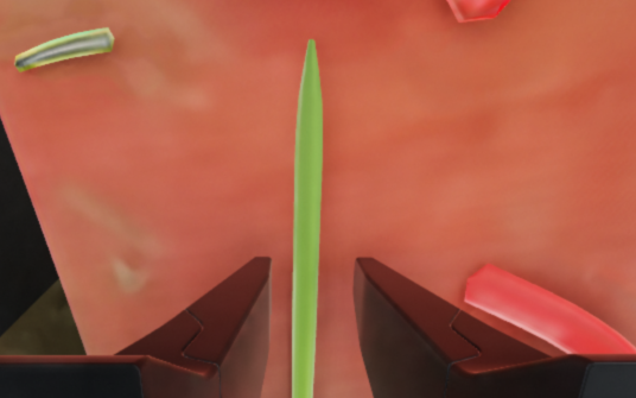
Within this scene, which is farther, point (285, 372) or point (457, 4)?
point (285, 372)

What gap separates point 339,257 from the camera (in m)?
0.115

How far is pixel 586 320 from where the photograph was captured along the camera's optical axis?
11.8cm

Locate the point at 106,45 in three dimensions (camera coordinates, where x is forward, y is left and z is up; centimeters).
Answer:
(9.5, 4.4, 3.2)

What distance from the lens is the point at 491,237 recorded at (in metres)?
0.115

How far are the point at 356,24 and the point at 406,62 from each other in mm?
13

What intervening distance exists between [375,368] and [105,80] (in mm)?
83

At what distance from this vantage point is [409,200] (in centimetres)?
11.1

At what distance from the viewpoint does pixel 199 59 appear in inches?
3.85

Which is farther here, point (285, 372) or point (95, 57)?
point (285, 372)

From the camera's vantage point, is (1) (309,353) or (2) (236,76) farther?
(1) (309,353)

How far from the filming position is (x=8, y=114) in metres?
0.100

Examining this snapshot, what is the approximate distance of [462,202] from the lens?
0.111 m

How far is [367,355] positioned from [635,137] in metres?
0.079

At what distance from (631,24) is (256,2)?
0.079 metres

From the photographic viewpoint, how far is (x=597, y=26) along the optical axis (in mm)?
98

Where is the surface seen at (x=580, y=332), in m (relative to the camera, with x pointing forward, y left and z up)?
(0.118, -0.067, -0.034)

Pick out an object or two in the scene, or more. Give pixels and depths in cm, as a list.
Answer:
- stray green leaf [303,187]: 10.7 cm
- red tie strip [530,316]: 11.8 cm
